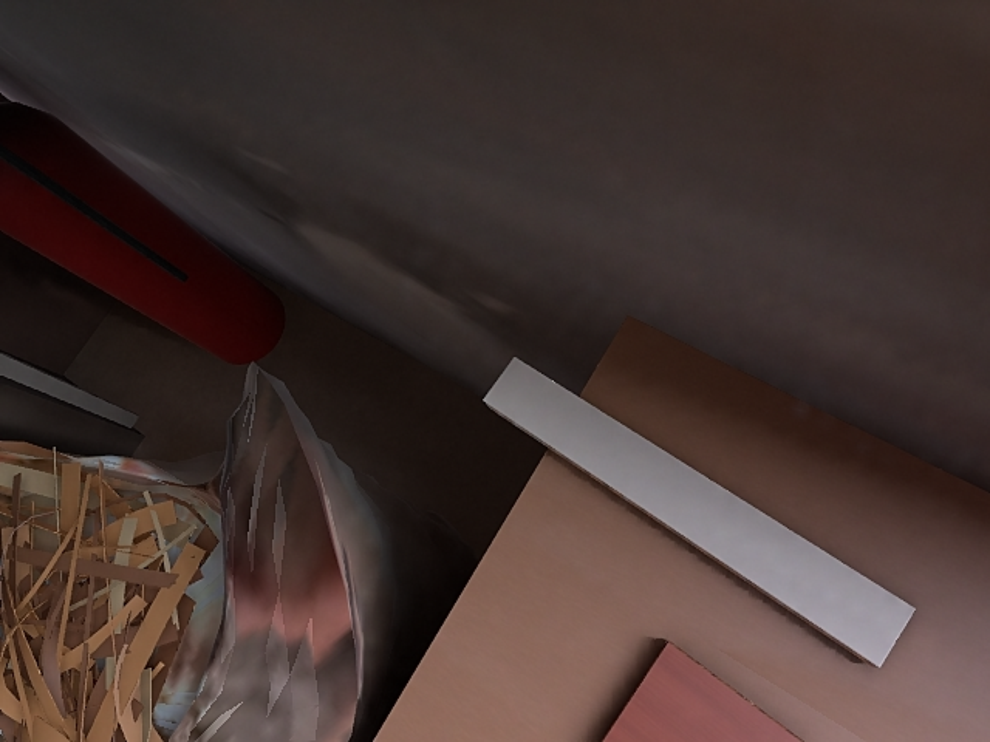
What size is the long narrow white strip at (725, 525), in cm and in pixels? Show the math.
True size ≈ 27.8 cm
Endpoints: (501, 375), (896, 639)
Size in the image = √((896 - 501)² + (639 - 375)²) = 475 px
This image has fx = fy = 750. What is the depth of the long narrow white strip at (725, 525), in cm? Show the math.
Depth = focal length · true size / size in the image = 750 · 27.8 / 475 = 43.9 cm
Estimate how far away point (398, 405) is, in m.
1.445
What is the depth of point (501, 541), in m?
0.496
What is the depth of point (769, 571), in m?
0.429
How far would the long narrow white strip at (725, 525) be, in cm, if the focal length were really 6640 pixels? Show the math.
Depth = focal length · true size / size in the image = 6640 · 27.8 / 475 = 388.6 cm
